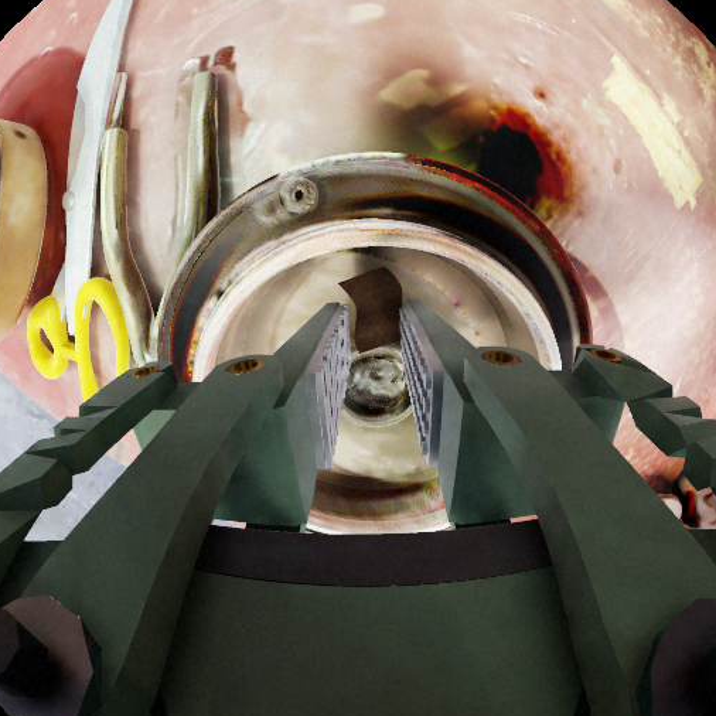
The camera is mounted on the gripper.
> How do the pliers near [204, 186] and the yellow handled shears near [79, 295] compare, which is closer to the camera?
the pliers
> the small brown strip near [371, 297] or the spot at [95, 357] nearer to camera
the small brown strip near [371, 297]
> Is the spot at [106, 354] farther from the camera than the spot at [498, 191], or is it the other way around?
the spot at [106, 354]
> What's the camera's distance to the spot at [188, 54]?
91 millimeters
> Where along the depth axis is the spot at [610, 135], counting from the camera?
99 millimeters
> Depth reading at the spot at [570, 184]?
114 millimeters
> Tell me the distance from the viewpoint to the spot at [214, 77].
93 millimeters
